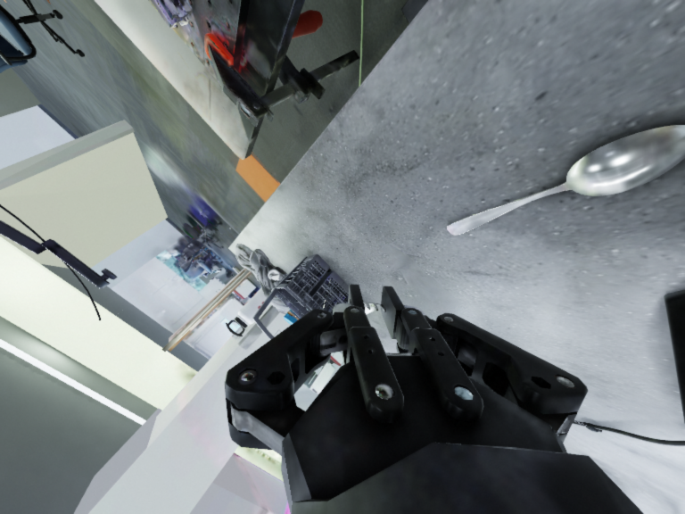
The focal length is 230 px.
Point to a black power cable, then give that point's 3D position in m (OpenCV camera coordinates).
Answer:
[592, 426], at (0.438, 0.297, 0.394)

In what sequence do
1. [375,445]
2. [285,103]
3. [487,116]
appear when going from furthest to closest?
1. [285,103]
2. [487,116]
3. [375,445]

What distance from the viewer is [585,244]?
0.211m

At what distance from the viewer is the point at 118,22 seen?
0.375 m

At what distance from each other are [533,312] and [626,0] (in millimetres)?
299

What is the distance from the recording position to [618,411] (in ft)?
1.125

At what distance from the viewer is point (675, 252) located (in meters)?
0.178

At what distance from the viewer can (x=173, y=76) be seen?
392 millimetres

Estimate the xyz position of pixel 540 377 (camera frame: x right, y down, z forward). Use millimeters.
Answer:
(75, 46, 86)

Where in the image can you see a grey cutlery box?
[305, 293]

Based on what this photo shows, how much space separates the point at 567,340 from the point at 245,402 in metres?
0.410

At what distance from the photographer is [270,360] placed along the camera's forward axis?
8.6cm

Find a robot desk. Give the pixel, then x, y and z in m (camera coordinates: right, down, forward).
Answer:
(198, 53), at (-0.194, -0.274, 0.303)

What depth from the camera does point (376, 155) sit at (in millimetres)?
273

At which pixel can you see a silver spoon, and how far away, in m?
(586, 175), 0.166 m

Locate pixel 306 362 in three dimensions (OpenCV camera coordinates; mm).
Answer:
(-19, 55, 116)

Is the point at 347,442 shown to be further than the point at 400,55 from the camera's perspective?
No

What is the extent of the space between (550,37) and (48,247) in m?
0.989

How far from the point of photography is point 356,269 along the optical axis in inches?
20.16

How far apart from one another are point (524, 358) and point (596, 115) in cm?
17.8
